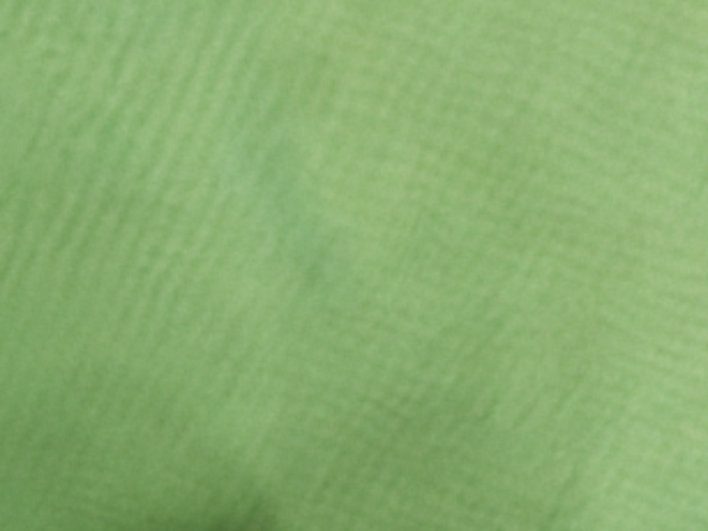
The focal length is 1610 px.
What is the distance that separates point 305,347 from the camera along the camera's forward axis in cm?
14.6

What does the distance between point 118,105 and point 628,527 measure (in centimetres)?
6.5

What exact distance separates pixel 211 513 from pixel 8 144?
0.138 feet

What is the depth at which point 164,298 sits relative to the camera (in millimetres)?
143

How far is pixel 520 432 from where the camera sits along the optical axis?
0.499 feet

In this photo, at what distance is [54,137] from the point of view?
0.441ft

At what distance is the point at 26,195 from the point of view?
5.39 inches

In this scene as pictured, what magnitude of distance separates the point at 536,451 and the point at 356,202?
0.106 ft

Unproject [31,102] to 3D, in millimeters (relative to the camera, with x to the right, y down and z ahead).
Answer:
(-27, -14, 133)

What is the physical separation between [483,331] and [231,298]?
0.075 ft

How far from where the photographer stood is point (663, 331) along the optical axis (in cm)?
14.8

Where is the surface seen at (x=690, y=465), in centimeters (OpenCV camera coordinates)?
(3.2, 1.9, 15.5)

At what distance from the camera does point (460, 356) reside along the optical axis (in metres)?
0.148

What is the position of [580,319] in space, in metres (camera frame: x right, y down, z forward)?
(0.020, 0.005, 0.147)

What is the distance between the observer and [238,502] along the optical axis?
15.4 cm

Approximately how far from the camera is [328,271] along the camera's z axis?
0.141 metres
